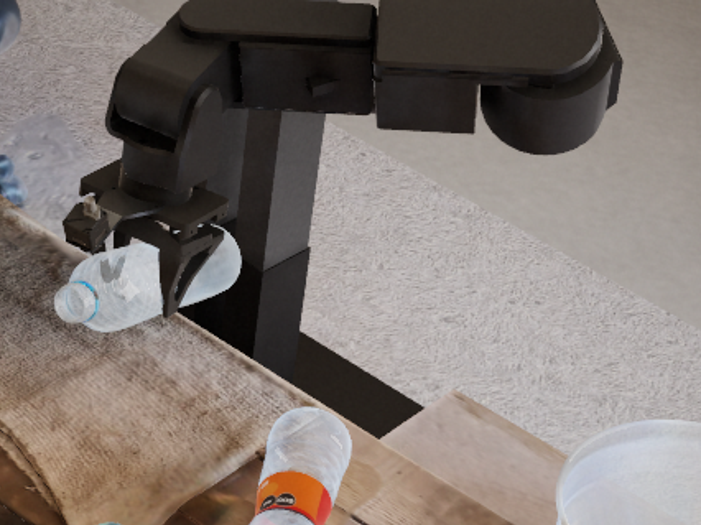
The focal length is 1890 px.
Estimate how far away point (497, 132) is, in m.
1.464
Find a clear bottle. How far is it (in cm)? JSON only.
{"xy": [116, 298], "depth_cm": 144.3}
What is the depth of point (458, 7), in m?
1.398
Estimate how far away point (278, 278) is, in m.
2.112
